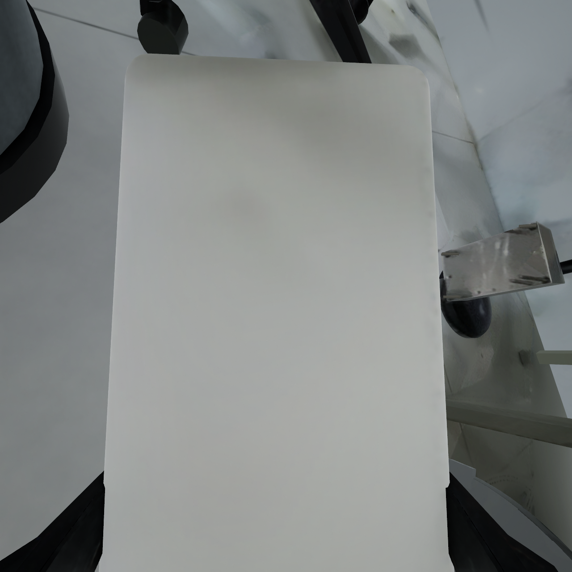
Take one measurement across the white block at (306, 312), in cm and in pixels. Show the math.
Physical size: about 9.4 cm
Endpoints: (112, 312), (441, 312)
Size in pixels = 441 - 112 = 329 px
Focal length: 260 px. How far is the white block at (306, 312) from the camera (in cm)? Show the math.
Depth = focal length * physical size / size in pixels = 260 * 9.4 / 329 = 7.4 cm
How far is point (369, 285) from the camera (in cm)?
7.5
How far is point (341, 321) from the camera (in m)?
0.07
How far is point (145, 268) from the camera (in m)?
0.07
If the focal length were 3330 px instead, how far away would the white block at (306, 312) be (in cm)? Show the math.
Depth = focal length * physical size / size in pixels = 3330 * 9.4 / 329 = 95.1 cm
